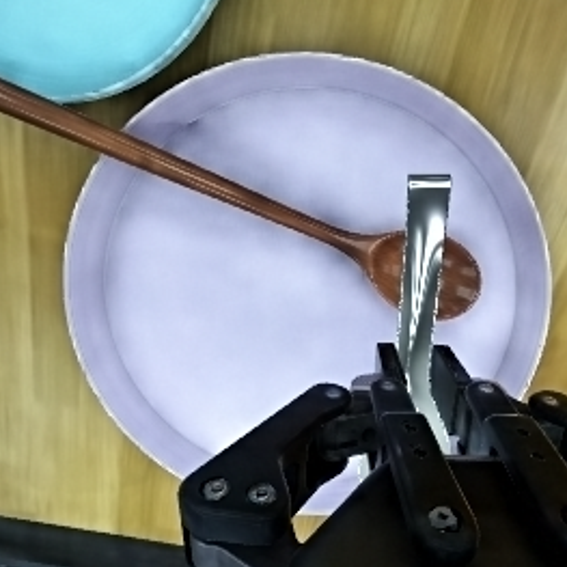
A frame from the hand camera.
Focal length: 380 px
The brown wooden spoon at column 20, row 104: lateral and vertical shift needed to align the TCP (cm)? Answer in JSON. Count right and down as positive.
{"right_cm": -15.5, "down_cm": -10.5}
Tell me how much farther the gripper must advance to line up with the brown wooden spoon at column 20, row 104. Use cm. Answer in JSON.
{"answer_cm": 1.1}
